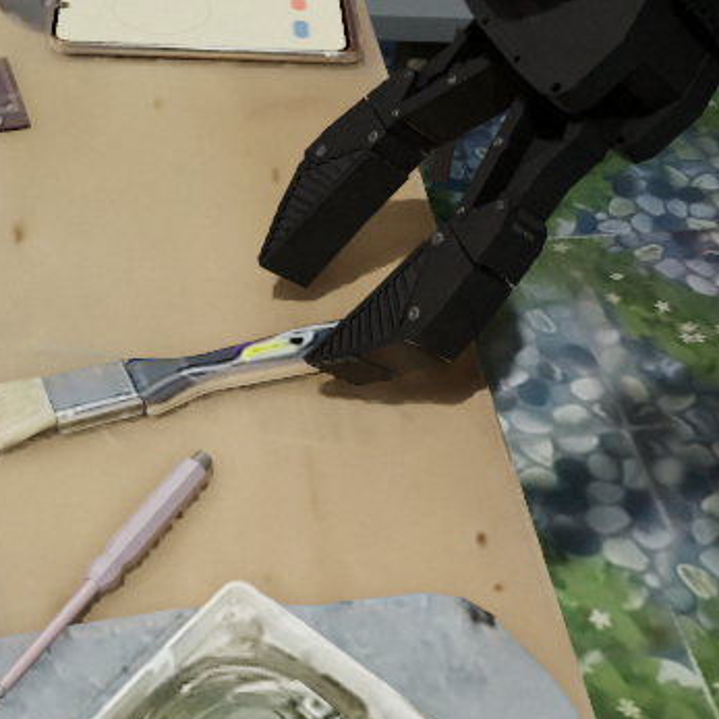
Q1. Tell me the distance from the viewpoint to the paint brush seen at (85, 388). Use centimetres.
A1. ~44.9 centimetres

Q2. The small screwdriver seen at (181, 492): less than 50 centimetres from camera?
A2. Yes

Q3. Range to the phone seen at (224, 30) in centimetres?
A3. ~63.5 centimetres

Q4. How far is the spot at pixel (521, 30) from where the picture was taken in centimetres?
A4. ~39.6 centimetres

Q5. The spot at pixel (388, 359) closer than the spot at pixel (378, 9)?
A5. Yes

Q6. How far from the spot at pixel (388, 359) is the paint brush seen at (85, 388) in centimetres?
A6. ~11.7 centimetres

